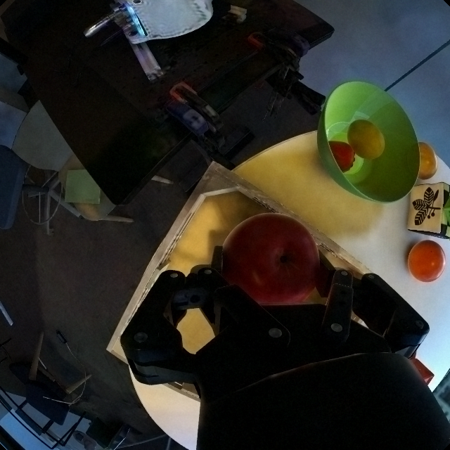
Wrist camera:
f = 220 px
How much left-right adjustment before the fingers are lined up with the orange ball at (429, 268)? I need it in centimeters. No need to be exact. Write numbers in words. Right twenty-eight centimetres.
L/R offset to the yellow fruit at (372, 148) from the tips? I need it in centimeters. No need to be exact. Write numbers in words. Right sixteen centimetres.
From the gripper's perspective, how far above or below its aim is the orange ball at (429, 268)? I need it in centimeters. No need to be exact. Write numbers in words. Down five centimetres.
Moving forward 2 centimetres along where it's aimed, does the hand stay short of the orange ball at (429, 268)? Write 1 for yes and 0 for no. 1
